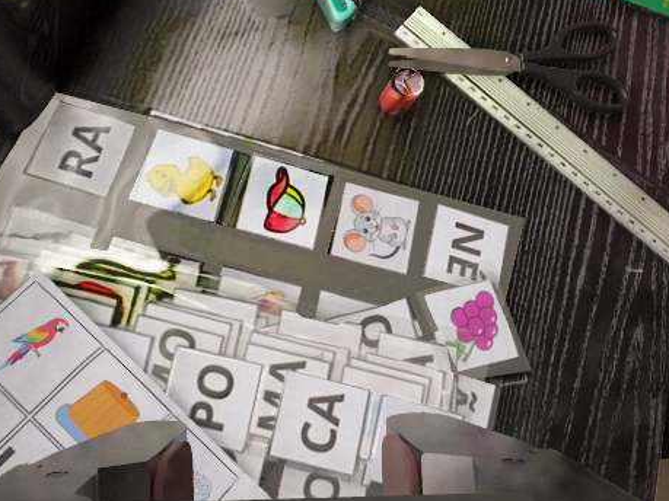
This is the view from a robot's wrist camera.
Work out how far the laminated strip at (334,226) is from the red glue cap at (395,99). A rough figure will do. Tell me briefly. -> Around 9 cm.
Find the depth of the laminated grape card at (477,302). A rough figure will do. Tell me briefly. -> About 41 cm from the camera.
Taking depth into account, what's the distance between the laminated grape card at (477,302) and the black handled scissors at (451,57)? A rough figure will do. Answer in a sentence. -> That's roughly 17 cm.
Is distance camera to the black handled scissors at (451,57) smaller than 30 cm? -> No.
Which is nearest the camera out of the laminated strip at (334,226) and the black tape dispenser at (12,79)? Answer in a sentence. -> The black tape dispenser sits closer.
